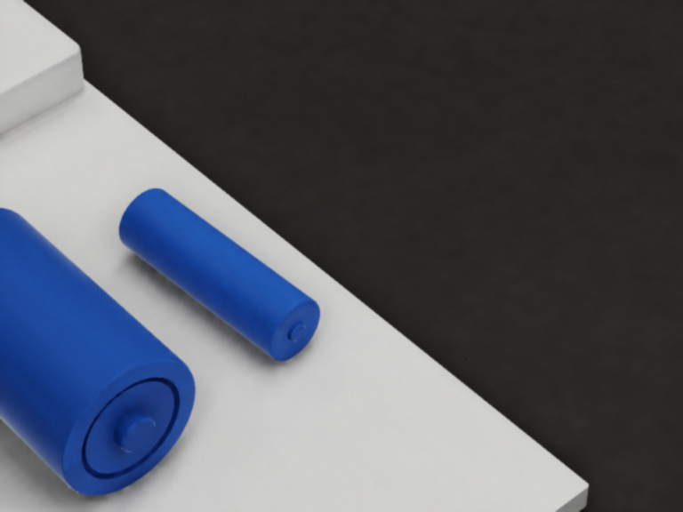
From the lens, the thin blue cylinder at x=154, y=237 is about 0.496 m away.
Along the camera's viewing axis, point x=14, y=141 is 0.538 m out.
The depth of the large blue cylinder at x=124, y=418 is 0.449 m.
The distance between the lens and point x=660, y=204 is 0.535 m.
